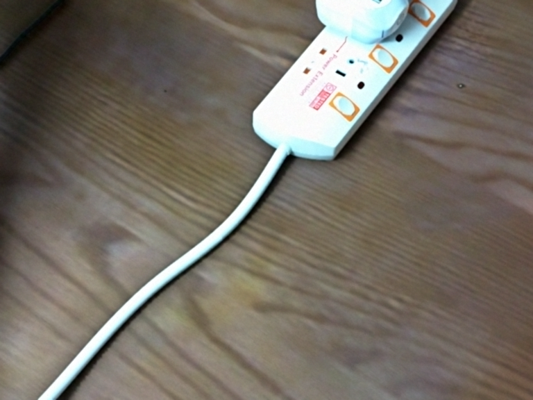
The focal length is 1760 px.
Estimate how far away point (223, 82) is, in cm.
131.5
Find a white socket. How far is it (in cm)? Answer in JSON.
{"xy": [329, 89], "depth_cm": 127.8}
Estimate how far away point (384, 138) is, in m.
1.289
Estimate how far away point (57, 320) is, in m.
1.198
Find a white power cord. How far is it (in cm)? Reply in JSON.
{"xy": [183, 261], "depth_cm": 121.5}
